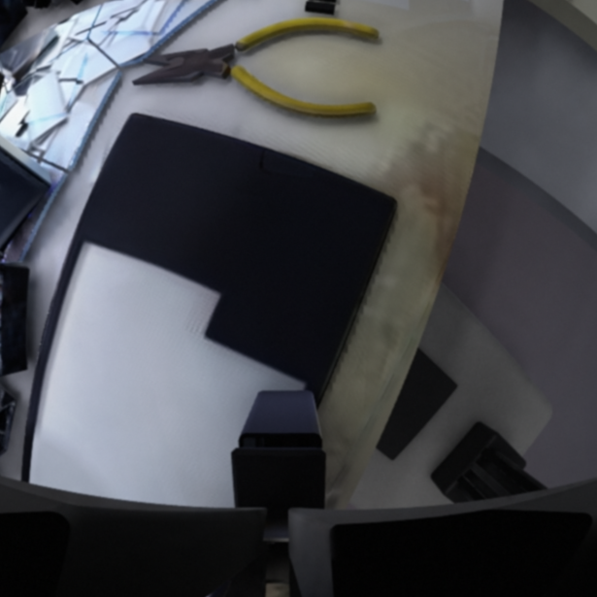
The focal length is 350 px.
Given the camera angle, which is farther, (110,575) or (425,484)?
(425,484)

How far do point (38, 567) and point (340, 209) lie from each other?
0.473 ft

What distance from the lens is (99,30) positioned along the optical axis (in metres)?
0.144

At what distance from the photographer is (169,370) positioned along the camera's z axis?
141 mm

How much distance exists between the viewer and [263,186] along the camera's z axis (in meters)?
0.143

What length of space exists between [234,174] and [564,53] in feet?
2.359

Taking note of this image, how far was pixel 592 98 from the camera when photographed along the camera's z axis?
0.464 meters

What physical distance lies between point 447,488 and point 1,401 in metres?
0.679

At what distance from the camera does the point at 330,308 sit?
0.465 ft

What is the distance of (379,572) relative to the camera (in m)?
0.036

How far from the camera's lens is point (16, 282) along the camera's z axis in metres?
0.129

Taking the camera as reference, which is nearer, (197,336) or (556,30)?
(197,336)

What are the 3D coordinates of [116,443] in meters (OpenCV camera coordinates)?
(-0.084, 0.066, 0.139)

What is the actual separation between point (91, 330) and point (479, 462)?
2.177 feet

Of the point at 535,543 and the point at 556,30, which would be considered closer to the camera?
the point at 535,543

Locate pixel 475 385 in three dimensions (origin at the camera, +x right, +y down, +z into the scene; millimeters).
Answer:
(359, 171, 641)

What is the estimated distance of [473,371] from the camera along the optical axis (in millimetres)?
642
